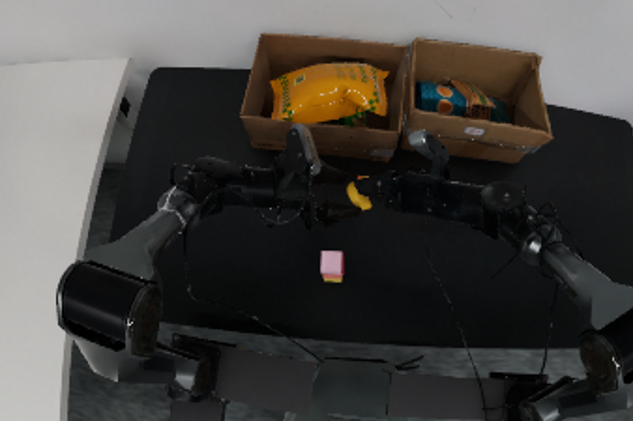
### how long the yellow snack bag @ (347, 96) in real life
That's around 21.4 cm.

